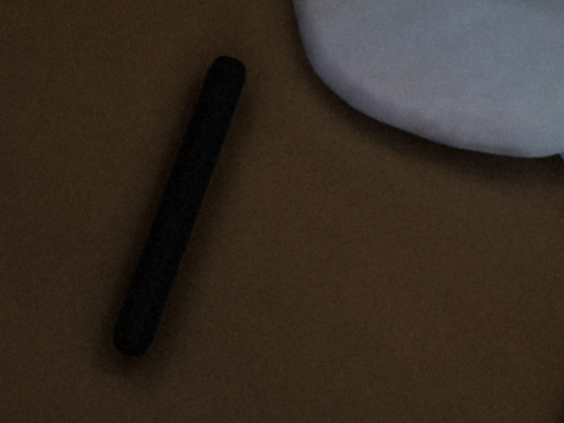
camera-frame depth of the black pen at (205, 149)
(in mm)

962 mm

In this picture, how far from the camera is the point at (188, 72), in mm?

987 mm

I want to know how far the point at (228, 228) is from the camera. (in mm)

968 mm

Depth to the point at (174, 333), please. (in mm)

953 mm

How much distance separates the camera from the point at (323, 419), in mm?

943 mm

